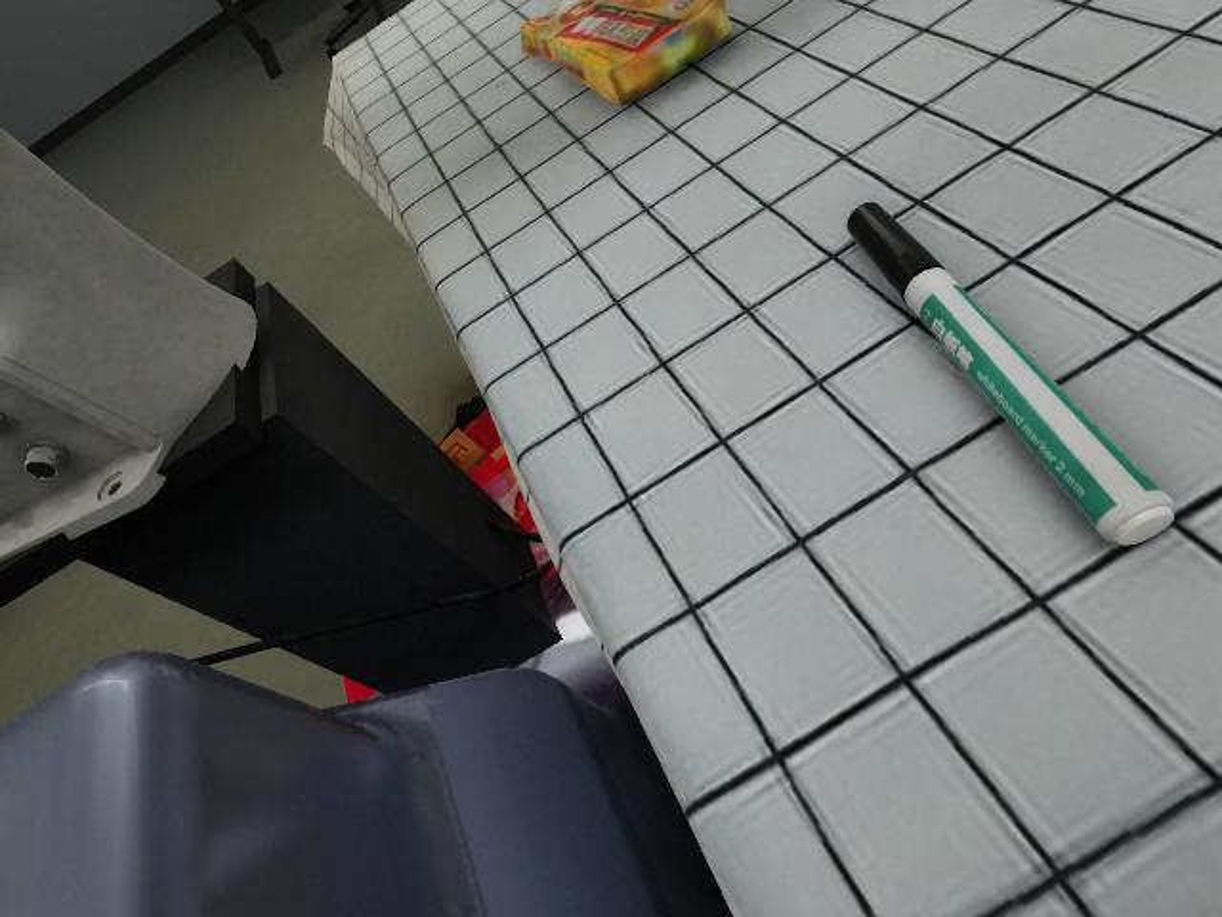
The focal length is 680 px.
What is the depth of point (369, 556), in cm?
45.5
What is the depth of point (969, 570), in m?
0.181
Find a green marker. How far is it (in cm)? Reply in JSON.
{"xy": [1070, 430], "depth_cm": 17.5}
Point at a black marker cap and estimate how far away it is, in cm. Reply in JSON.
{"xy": [913, 256], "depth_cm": 22.6}
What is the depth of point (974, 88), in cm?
28.3
